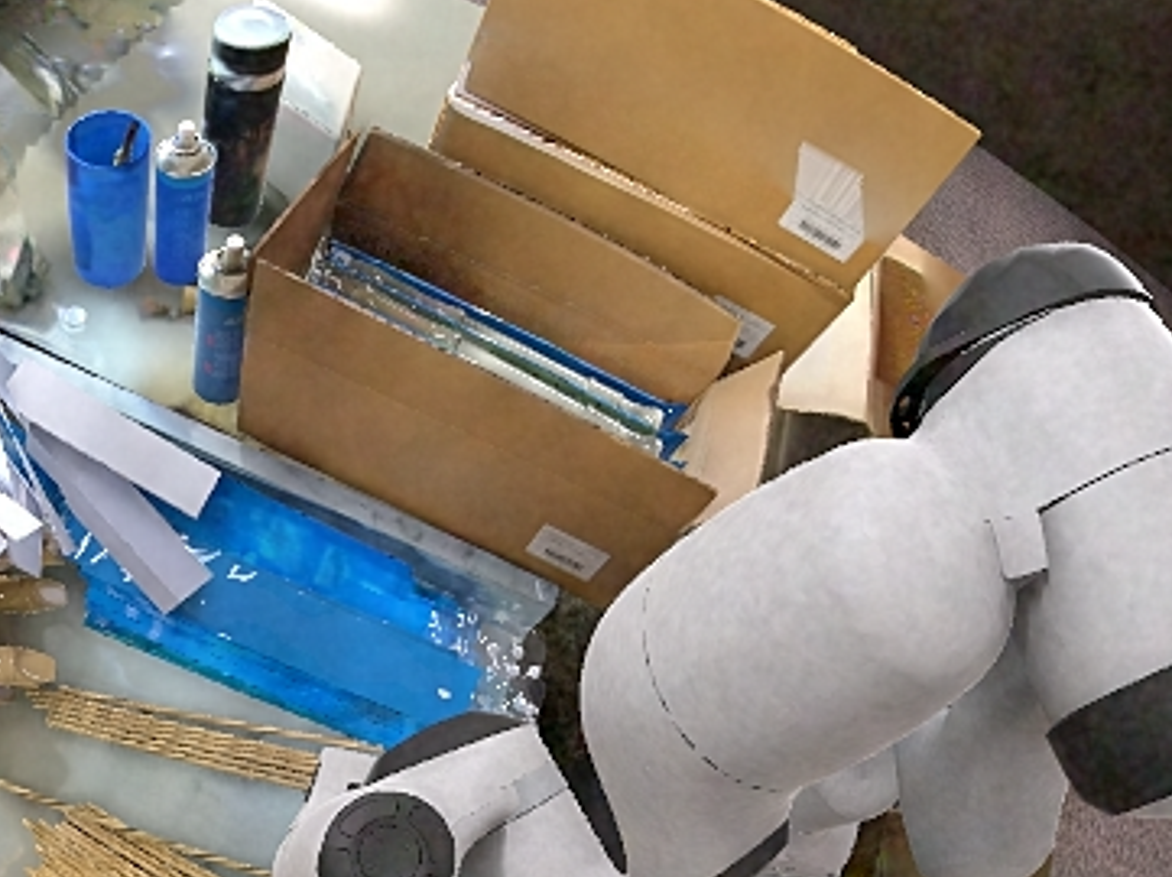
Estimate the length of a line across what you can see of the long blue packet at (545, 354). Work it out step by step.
True span ≈ 34.3 cm
Edge pixels: (318, 243), (677, 419)
Span in pixels = √((677 − 318)² + (419 − 243)²) = 400 px
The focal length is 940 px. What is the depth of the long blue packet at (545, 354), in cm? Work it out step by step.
Distance from the camera = focal length × true span / span in pixels = 940 × 34.3 / 400 = 80.6 cm
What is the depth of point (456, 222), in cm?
76.8
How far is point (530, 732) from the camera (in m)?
0.550
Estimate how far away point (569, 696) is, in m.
1.548
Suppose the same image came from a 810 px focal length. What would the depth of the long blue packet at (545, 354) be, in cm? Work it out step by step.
Distance from the camera = focal length × true span / span in pixels = 810 × 34.3 / 400 = 69.5 cm
